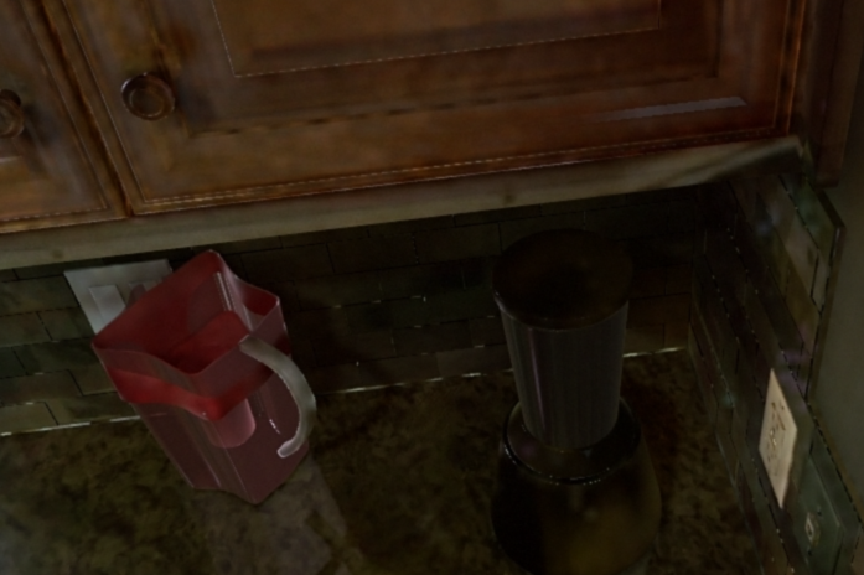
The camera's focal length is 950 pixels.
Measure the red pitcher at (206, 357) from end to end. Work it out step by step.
Physical size ≈ 27.5 cm
Edge pixels: (147, 281), (293, 469)
Size in pixels = √((293 - 147)² + (469 - 281)²) = 238 px
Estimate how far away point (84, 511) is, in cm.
112.6
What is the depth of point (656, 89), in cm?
64.9
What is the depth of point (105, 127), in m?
0.62
